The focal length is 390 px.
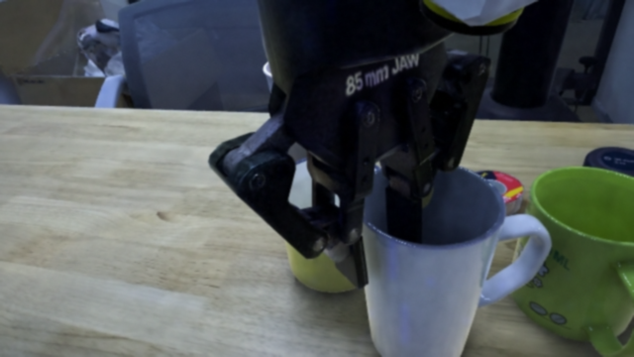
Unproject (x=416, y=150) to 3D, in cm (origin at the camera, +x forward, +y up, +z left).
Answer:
(17.4, 1.2, -4.4)

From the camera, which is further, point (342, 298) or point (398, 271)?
point (342, 298)

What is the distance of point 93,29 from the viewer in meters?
1.71

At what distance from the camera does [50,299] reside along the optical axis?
1.185ft

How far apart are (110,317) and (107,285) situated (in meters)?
0.04

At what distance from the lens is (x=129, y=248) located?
411 mm

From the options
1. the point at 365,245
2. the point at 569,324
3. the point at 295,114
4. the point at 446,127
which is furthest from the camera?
the point at 569,324

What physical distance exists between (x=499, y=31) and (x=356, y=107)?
8.2cm

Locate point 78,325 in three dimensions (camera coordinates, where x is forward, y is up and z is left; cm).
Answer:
(33.4, -12.5, 20.2)

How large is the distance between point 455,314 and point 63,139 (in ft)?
2.20

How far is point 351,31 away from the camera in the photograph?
0.12 m

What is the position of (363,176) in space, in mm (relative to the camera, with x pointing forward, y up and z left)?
(160, 1, -19)

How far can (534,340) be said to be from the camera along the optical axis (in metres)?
0.29

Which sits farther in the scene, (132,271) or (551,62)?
(551,62)

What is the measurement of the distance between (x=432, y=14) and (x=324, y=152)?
0.09 meters

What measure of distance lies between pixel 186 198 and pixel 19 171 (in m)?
0.29

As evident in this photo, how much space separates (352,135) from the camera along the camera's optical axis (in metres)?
0.15

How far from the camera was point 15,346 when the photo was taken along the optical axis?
323 millimetres

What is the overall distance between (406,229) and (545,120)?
1453mm

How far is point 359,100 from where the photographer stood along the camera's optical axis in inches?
5.91

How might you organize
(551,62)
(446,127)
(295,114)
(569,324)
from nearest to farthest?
(295,114) < (446,127) < (569,324) < (551,62)

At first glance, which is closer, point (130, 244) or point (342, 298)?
point (342, 298)

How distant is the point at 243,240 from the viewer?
40.5 centimetres
